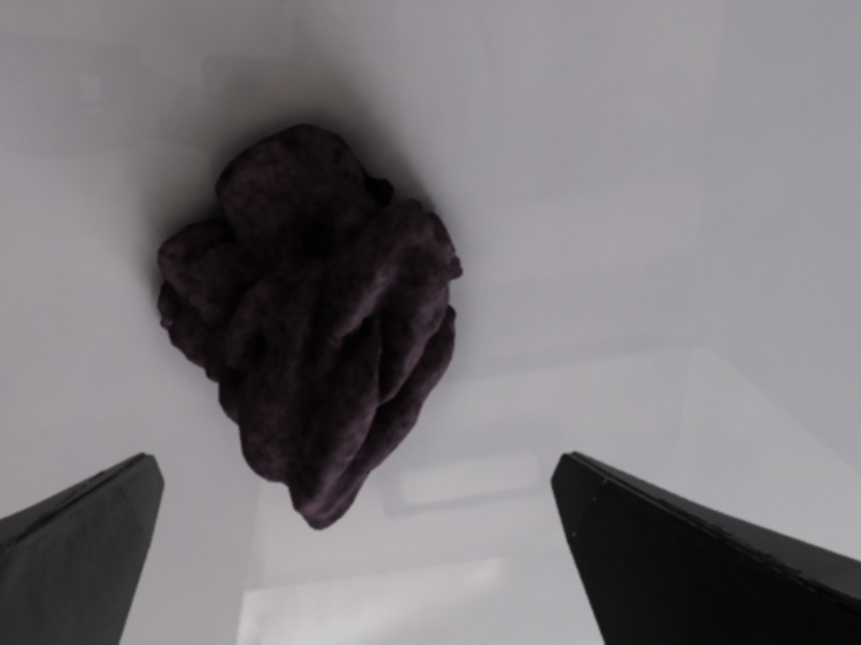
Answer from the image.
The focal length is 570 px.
The remaining forward travel before the fingers are even with the dark brown cloth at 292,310 is 1.4 in.
Relative to the camera, the point at 140,151 sits at a depth of 6.0 in.
Looking down the gripper's axis, the fingertips are behind the point at 152,577 by 1.3 in.
The dark brown cloth is positioned to the gripper's left.
